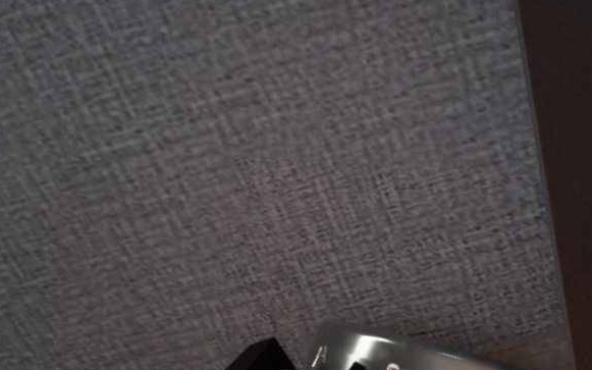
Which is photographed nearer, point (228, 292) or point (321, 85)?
point (321, 85)

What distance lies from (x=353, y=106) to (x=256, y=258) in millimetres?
85

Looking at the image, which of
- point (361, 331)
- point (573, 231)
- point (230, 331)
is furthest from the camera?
point (230, 331)

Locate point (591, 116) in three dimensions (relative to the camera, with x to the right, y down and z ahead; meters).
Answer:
(0.095, -0.022, 0.274)

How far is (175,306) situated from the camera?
398 millimetres

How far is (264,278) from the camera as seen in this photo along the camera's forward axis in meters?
0.390

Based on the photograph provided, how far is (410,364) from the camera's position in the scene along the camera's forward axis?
0.304 metres

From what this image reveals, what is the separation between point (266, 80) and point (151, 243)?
93mm

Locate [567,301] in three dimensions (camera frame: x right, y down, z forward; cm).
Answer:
(9.8, 4.2, 31.1)

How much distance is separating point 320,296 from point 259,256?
1.39 inches

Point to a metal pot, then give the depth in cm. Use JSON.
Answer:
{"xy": [409, 369], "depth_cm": 30.4}

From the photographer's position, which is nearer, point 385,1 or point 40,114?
point 385,1

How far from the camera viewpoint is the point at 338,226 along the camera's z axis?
0.376m

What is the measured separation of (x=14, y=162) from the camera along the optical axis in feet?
1.183

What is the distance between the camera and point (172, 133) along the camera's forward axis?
0.354 meters

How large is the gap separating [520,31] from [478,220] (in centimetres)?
12.7

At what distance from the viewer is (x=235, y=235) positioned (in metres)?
0.379

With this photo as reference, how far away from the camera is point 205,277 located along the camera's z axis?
390 mm
